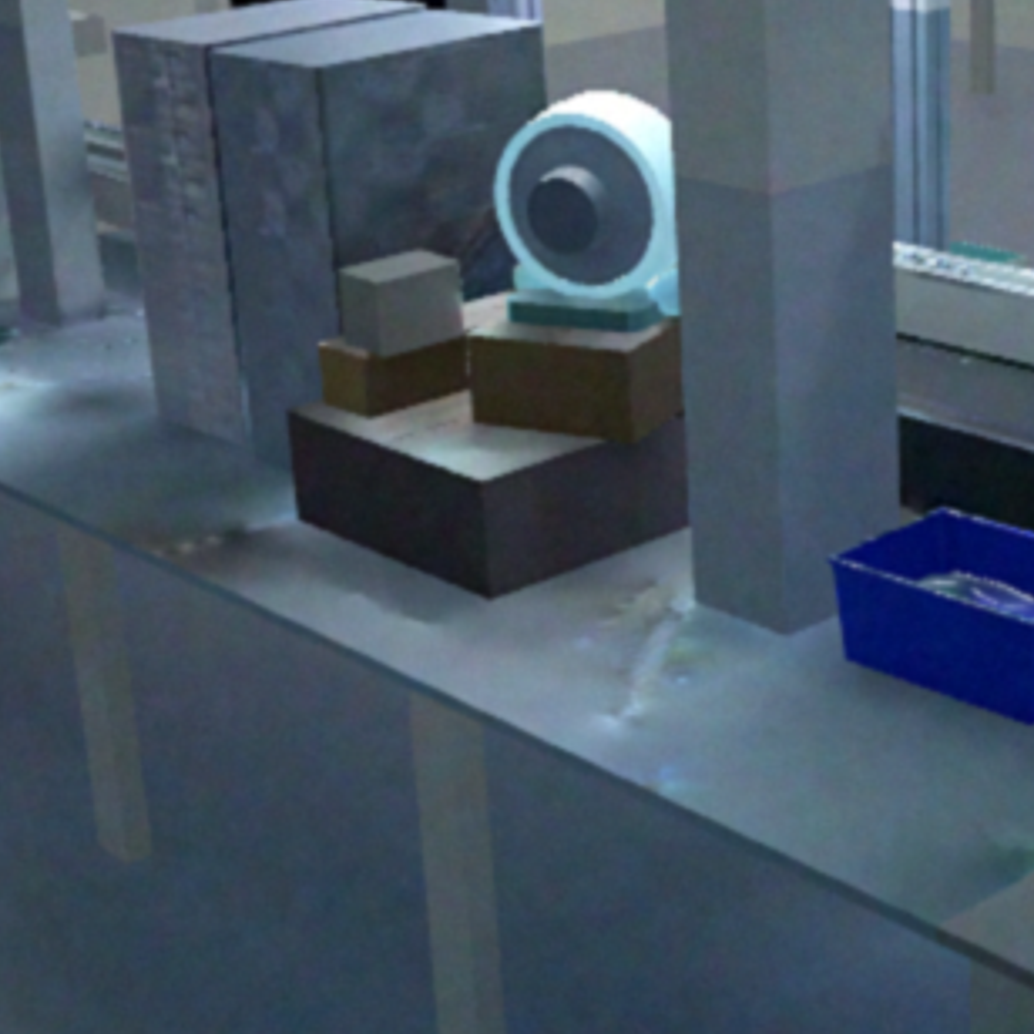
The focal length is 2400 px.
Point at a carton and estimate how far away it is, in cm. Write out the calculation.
Pixel: (528, 374)
Edge pixels: (574, 436), (576, 329)
Span in the image = sqrt((576 - 574)^2 + (436 - 329)^2) = 107 px
True span ≈ 12.0 cm
Depth = focal length * true span / span in the image = 2400 * 12.0 / 107 = 269.2 cm
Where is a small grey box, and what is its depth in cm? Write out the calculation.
Pixel: (404, 283)
Edge pixels: (342, 308), (462, 298)
Span in the image = sqrt((462 - 342)^2 + (308 - 298)^2) = 120 px
True span ≈ 14.1 cm
Depth = focal length * true span / span in the image = 2400 * 14.1 / 120 = 282.0 cm
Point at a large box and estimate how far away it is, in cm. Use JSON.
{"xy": [404, 488], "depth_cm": 268.2}
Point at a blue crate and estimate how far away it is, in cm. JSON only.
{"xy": [887, 639], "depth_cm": 236.5}
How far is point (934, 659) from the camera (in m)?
2.326
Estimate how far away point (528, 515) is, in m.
2.620
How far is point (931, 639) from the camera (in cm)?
232.0
